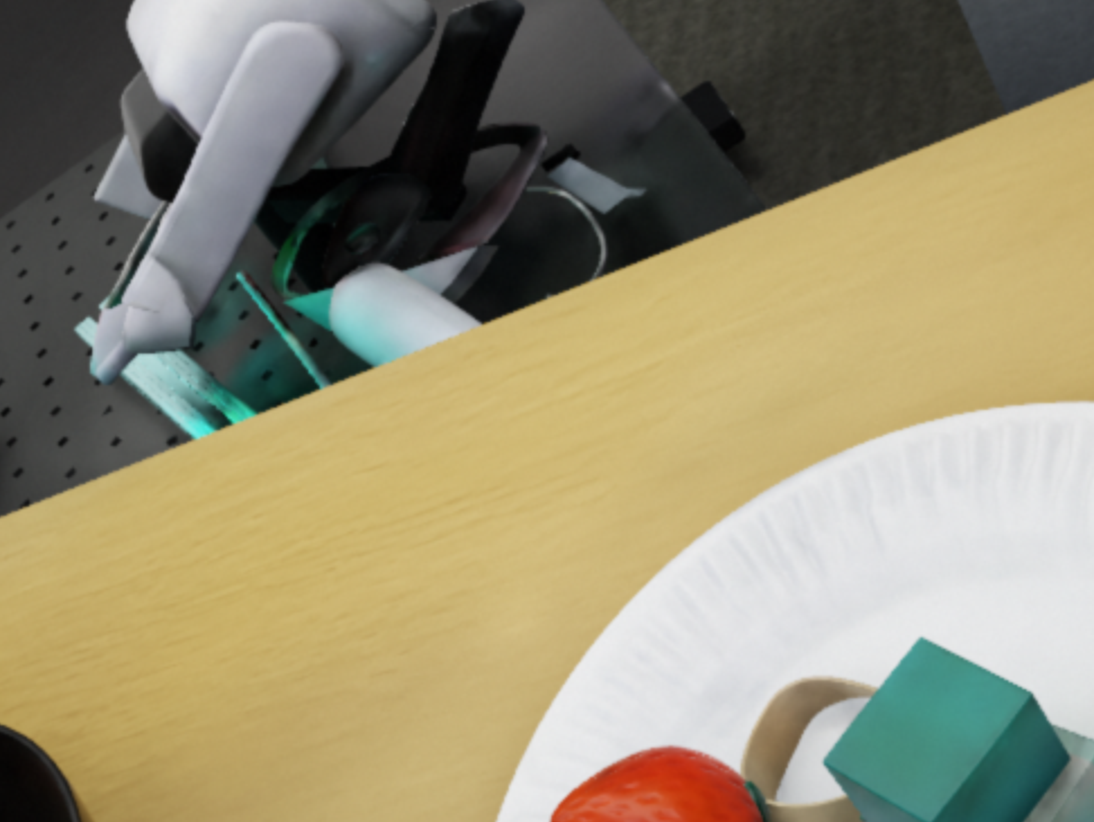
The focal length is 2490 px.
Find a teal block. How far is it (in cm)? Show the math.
Location: (955, 775)
Opposite edges: (871, 698), (1026, 817)
Span in pixels = √((1026 - 871)² + (817 - 698)²) = 195 px
Actual span ≈ 3.8 cm
Distance from the camera = focal length · actual span / span in pixels = 2490 · 3.8 / 195 = 48.5 cm
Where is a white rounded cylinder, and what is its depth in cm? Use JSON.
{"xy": [410, 316], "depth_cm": 93.1}
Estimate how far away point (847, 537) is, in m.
0.598
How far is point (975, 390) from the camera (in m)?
0.631
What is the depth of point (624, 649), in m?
0.609
